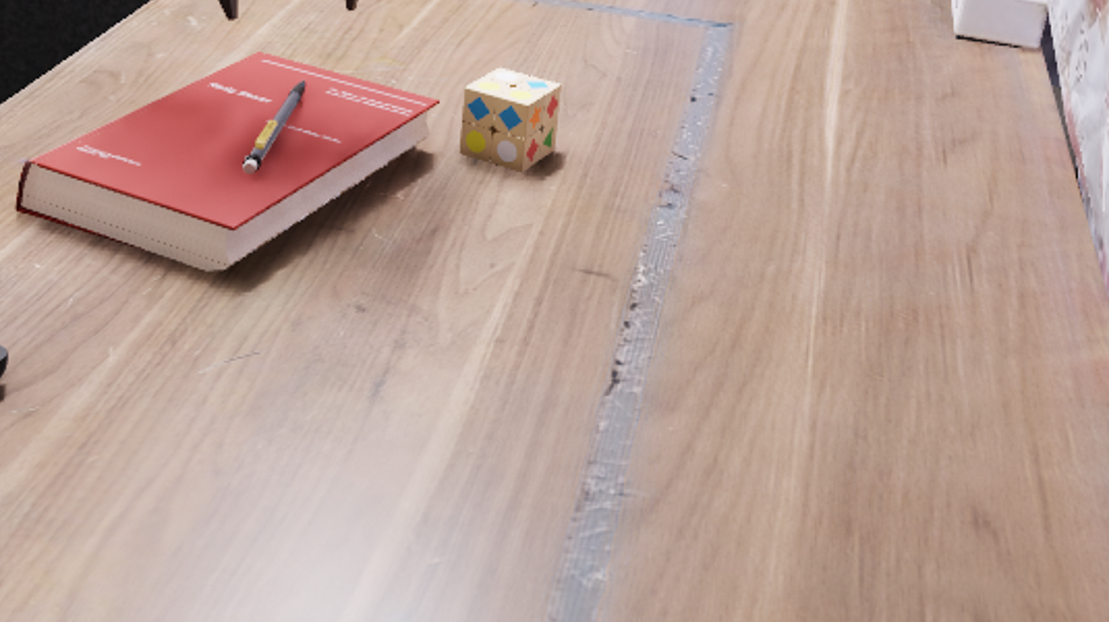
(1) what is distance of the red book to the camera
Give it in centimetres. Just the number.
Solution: 96.4
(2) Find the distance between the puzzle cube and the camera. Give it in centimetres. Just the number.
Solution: 107.2
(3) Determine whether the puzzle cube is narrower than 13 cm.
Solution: Yes
